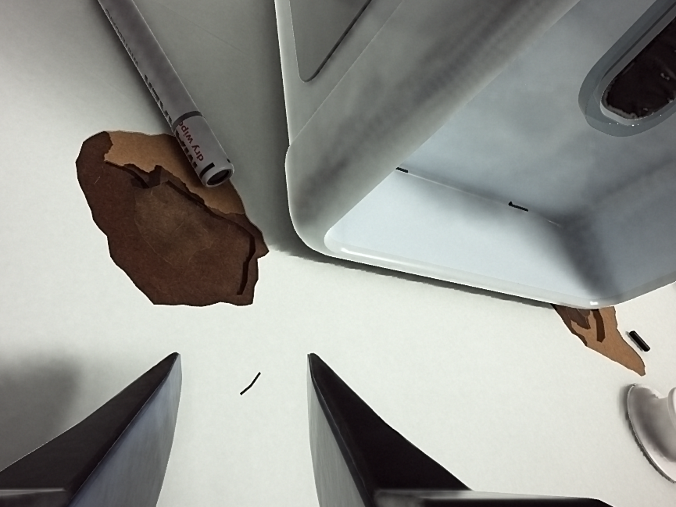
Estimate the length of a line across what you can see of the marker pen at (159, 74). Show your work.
True size ≈ 1.6 cm
Endpoints: (145, 83), (173, 67)
Size in pixels = √((173 − 145)² + (83 − 67)²) = 32 px
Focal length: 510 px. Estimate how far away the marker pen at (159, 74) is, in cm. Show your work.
Distance = focal length × true size ÷ size in pixels = 510 × 1.6 ÷ 32 = 25.5 cm
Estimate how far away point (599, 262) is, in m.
0.32
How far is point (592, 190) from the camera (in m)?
0.31
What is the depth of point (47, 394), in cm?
16.4
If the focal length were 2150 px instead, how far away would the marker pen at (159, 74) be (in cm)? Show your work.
Distance = focal length × true size ÷ size in pixels = 2150 × 1.6 ÷ 32 = 107.5 cm
